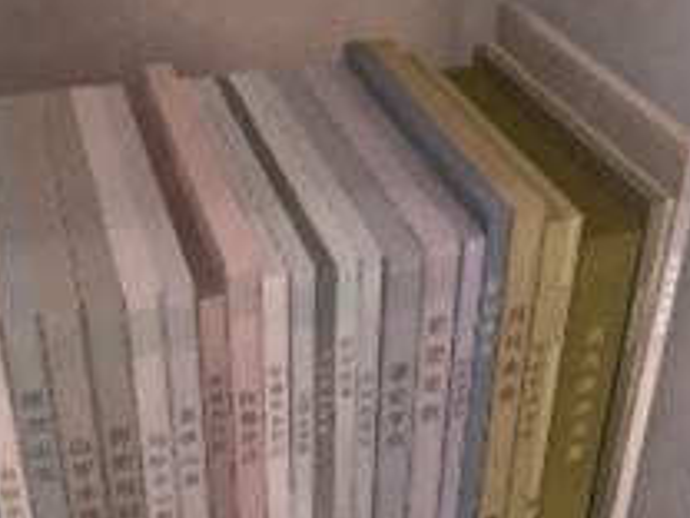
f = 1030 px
(1) How far back from the lens is point (250, 400) in centimeters? Reply in plain English.
Solution: It's roughly 37.9 cm from the lens.
(2) I'm checking: point (170, 257) further than 50 cm from the camera? Yes or no?
Solution: no
(3) Of point (369, 254) and point (499, 386), which one is farther from the camera? Reply in plain English.
Solution: Point (499, 386) sits farther back.
(4) So how far is point (250, 400) from point (645, 11) in centimeters? Reply in plain English.
Solution: They're about 22.1 cm apart.
(5) distance camera point (645, 11)
Answer in centimeters. Reply in plain English.
Solution: Point (645, 11) sits about 41.0 cm away.
(6) Between point (442, 214) and point (369, 254), what's the distance in centimeters? Reply in plain English.
Solution: Around 3.9 cm, point to point.
(7) does point (160, 499) exceed 20 cm in distance from the camera
Yes or no?
Solution: yes
